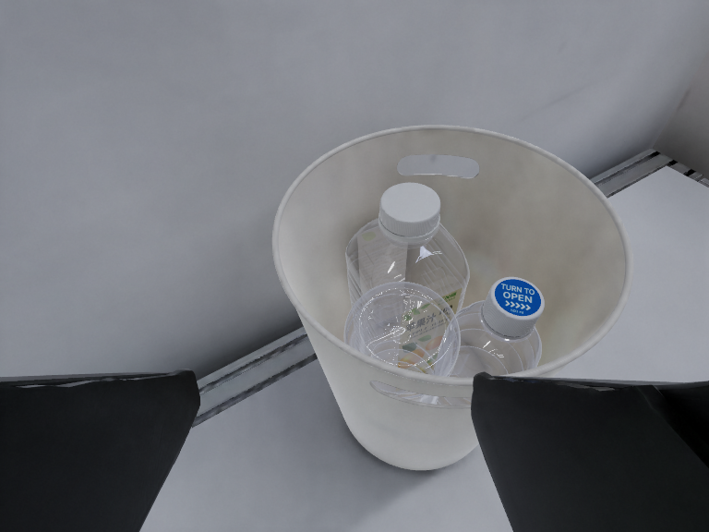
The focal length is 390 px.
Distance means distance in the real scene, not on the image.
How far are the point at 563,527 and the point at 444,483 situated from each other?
0.332 metres

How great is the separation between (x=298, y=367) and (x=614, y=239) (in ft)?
1.144

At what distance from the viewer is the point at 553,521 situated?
65mm

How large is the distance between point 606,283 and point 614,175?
0.545m

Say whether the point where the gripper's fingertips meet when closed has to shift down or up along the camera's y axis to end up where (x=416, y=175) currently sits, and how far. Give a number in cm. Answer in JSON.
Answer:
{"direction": "up", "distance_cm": 9.9}

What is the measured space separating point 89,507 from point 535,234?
11.37 inches

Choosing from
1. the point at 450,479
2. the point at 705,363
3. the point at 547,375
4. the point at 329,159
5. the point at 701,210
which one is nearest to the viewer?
the point at 547,375

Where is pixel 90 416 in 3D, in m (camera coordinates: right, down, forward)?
(-0.044, 0.025, 0.064)

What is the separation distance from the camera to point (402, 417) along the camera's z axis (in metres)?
0.220

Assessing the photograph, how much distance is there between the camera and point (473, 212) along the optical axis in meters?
0.319

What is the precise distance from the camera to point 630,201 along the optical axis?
56.6 cm

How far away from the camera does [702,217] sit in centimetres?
53.9

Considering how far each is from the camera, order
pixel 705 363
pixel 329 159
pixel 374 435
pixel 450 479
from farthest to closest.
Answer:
pixel 705 363 > pixel 450 479 > pixel 374 435 > pixel 329 159

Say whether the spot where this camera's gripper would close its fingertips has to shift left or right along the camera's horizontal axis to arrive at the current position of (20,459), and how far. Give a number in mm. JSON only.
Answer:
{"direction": "left", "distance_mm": 38}

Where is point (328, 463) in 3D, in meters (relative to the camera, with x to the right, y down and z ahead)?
(-0.025, 0.187, 0.367)

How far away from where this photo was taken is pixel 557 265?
0.269 meters

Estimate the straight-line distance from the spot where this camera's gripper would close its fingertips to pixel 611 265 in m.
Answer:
0.181

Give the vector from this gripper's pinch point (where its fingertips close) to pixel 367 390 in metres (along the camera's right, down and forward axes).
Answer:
(0.013, 0.039, 0.102)

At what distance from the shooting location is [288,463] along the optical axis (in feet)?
1.211

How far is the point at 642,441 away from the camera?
4.5 cm

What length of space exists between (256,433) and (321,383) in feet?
0.266

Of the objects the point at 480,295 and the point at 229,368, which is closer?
the point at 480,295

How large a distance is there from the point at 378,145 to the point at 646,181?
53.2cm

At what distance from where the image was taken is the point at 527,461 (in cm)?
7.3

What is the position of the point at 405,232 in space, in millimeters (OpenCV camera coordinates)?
(32, -21, 243)

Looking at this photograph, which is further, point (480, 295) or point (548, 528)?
point (480, 295)

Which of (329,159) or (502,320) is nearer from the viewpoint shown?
(502,320)
